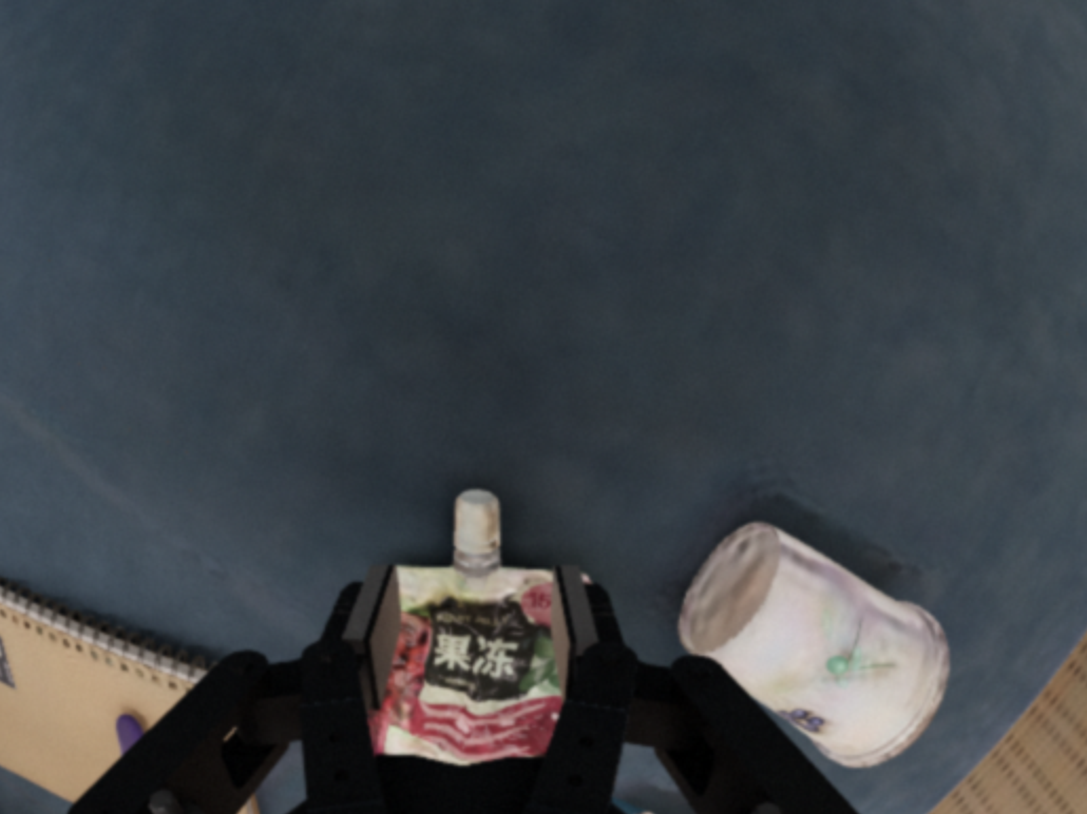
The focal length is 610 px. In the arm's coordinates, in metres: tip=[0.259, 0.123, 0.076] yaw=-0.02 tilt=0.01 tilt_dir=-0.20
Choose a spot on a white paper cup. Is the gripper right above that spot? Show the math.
White paper cup: pixel (771, 595)
Where the gripper would land: (477, 535)
Offset right in the image ≈ 0.092 m
Offset up in the image ≈ -0.007 m
Image right, in the arm's axes = (cos(yaw), sin(yaw)) = (cos(-0.02), sin(-0.02)) = (1.000, -0.020)
Image up, in the arm's axes = (-sin(yaw), cos(yaw)) = (0.020, 1.000)
Move = offset right × image right + offset up × image up = 0.092 × (1.000, -0.020) + (-0.007) × (0.020, 1.000) = (0.092, -0.009) m
New position = tip + move = (0.259, 0.123) + (0.092, -0.009) = (0.351, 0.114) m
Length of the move = √(0.092² + (-0.009)²) = 0.092 m
Lined up (within 0.02 m)? 0.092 ≥ 0.02, so no
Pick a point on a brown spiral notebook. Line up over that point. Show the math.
Brown spiral notebook: pixel (7, 692)
Where the gripper would land: (477, 535)
Offset right in the image ≈ -0.261 m
Offset up in the image ≈ -0.110 m
Image right, in the arm's axes = (cos(yaw), sin(yaw)) = (cos(-0.02), sin(-0.02)) = (1.000, -0.020)
Image up, in the arm's axes = (-sin(yaw), cos(yaw)) = (0.020, 1.000)
Move = offset right × image right + offset up × image up = -0.261 × (1.000, -0.020) + (-0.110) × (0.020, 1.000) = (-0.263, -0.105) m
New position = tip + move = (0.259, 0.123) + (-0.263, -0.105) = (-0.004, 0.018) m
Length of the move = √((-0.263)² + (-0.105)²) = 0.283 m
Lined up already (within 0.02 m)? 0.283 ≥ 0.02, so no
